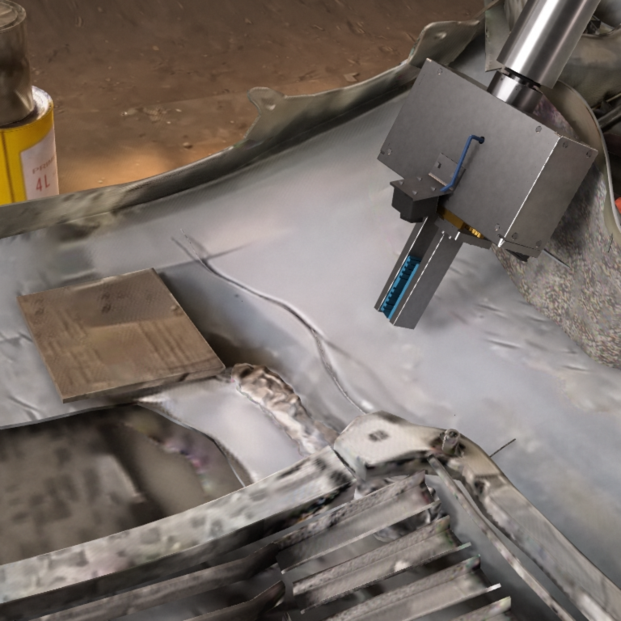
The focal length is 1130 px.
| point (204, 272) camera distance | 91.3 centimetres |
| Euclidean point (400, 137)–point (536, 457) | 25.1 centimetres |
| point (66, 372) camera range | 80.3 centimetres |
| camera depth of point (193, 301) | 89.1 centimetres |
